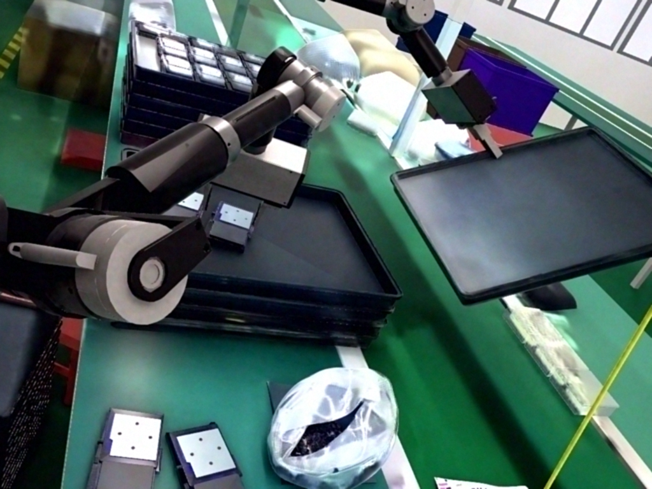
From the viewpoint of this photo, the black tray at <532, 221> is 0.94 metres away.
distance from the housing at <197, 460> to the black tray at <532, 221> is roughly 0.62 metres
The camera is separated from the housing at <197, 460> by 0.64 metres.
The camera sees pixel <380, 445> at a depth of 0.68 metres.
